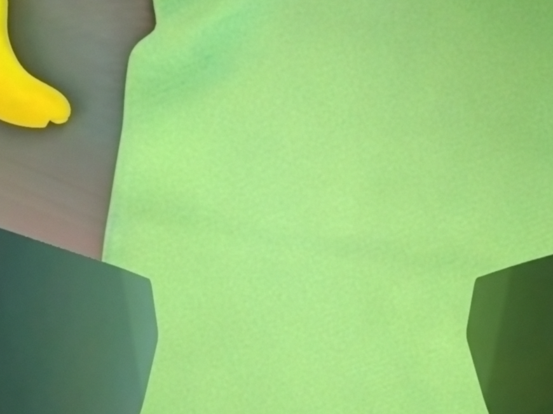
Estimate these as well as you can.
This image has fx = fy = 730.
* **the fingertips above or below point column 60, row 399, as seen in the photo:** above
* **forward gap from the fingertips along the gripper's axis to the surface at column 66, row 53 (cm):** 17.3
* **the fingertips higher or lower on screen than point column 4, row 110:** lower
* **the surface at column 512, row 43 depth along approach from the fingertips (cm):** 18.3
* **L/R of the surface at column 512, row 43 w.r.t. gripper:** right
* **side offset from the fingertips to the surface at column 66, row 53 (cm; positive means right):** -8.7
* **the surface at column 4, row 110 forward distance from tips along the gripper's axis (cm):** 14.5
